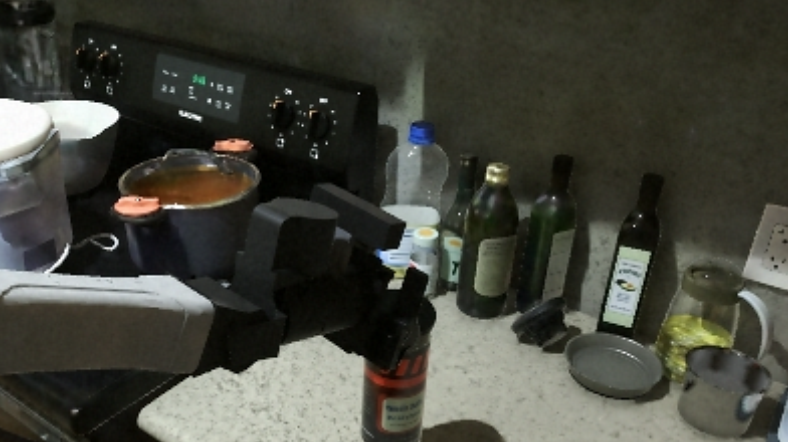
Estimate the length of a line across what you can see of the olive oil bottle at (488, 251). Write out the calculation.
True span ≈ 8.0 cm
Opposite edges: (462, 247), (514, 255)
Span in the image = √((514 - 462)² + (255 - 247)²) = 53 px
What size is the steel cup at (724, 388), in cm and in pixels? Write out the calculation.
True span ≈ 12.0 cm
Opposite edges: (715, 435), (732, 349)
Span in the image = √((732 - 715)² + (435 - 349)²) = 88 px
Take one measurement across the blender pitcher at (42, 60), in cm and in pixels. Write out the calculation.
True span ≈ 15.3 cm
Opposite edges: (0, 63), (70, 59)
Span in the image = √((70 - 0)² + (63 - 59)²) = 70 px
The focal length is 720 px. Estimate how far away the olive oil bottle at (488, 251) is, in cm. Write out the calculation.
Distance from the camera = focal length × true span / span in the image = 720 × 8.0 / 53 = 108.7 cm
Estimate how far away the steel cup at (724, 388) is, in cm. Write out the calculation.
Distance from the camera = focal length × true span / span in the image = 720 × 12.0 / 88 = 98.2 cm
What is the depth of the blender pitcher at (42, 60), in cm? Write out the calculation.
Distance from the camera = focal length × true span / span in the image = 720 × 15.3 / 70 = 157.4 cm
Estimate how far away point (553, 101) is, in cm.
108.7
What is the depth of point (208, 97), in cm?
135.1
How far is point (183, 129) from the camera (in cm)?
141.8
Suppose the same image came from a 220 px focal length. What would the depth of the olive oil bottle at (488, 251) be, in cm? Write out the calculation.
Distance from the camera = focal length × true span / span in the image = 220 × 8.0 / 53 = 33.2 cm
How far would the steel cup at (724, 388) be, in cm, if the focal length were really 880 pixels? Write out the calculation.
Distance from the camera = focal length × true span / span in the image = 880 × 12.0 / 88 = 120.0 cm
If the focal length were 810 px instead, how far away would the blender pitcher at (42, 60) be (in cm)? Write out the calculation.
Distance from the camera = focal length × true span / span in the image = 810 × 15.3 / 70 = 177.0 cm
